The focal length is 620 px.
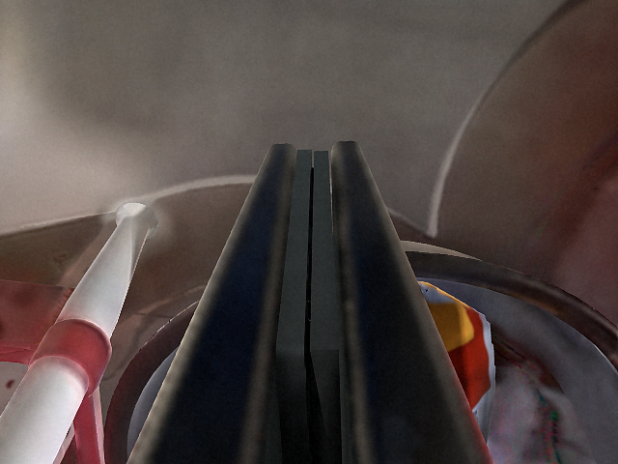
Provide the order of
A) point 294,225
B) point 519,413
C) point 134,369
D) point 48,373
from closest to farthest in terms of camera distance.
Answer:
point 294,225 → point 48,373 → point 134,369 → point 519,413

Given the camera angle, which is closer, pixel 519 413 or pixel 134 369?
pixel 134 369

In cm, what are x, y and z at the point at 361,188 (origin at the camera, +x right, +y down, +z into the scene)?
(0.6, -0.5, 6.8)

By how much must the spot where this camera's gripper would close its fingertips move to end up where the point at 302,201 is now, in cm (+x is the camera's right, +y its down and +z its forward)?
(-0.2, -0.3, -2.4)

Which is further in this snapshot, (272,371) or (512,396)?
(512,396)

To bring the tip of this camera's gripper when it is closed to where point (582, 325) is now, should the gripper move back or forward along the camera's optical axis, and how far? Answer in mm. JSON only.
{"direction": "forward", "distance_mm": 184}

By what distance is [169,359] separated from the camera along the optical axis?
1.164 ft

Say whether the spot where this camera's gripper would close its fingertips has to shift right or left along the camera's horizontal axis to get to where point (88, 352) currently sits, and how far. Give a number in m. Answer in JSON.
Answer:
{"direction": "left", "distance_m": 0.097}

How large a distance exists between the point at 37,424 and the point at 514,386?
30.5 cm

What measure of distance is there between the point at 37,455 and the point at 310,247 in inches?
8.22

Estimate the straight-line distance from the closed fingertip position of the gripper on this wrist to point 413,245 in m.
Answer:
0.226

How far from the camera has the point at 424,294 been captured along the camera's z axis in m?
0.346

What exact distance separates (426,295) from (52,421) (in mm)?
200

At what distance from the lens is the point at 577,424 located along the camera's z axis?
1.237 feet

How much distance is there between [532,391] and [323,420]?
404 millimetres

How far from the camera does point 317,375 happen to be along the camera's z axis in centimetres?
4.3

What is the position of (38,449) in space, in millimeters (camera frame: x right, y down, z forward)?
(-100, 80, 228)

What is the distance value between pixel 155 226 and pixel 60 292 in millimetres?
66

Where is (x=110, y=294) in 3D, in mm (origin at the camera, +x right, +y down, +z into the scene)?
(-97, 31, 303)

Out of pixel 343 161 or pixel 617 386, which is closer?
pixel 343 161

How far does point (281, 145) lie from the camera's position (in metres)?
0.086

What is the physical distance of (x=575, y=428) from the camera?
379 millimetres

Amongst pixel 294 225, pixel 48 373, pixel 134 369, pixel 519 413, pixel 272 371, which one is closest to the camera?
pixel 272 371

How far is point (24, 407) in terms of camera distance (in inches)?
9.38

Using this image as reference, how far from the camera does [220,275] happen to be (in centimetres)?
5.1

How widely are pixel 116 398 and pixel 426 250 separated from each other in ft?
0.570

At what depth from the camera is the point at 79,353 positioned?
26.6 cm
